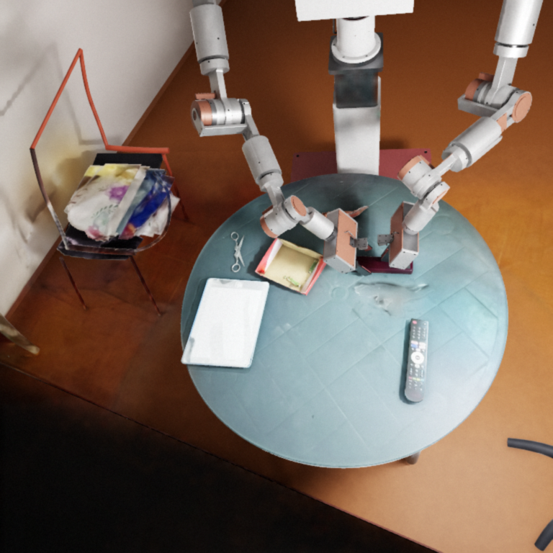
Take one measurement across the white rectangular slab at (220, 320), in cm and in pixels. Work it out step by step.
Actual size ≈ 19.0 cm
Edges: (195, 315), (259, 330)
Size in the image = √((259 − 195)² + (330 − 315)²) = 66 px
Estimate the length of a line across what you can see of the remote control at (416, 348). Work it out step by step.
Actual size ≈ 21.9 cm
Edges: (414, 402), (418, 319)
Size in the image = √((418 − 414)² + (402 − 319)²) = 83 px
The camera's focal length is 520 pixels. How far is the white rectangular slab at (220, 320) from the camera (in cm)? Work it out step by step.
Depth = focal length × actual size ÷ size in the image = 520 × 19.0 ÷ 66 = 149.7 cm
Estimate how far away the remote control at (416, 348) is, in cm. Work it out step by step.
Depth = focal length × actual size ÷ size in the image = 520 × 21.9 ÷ 83 = 137.2 cm
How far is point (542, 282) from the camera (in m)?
2.140
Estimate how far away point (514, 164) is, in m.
2.446
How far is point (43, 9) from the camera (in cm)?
216.2
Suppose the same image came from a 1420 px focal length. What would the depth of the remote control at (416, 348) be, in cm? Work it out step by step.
Depth = focal length × actual size ÷ size in the image = 1420 × 21.9 ÷ 83 = 374.7 cm
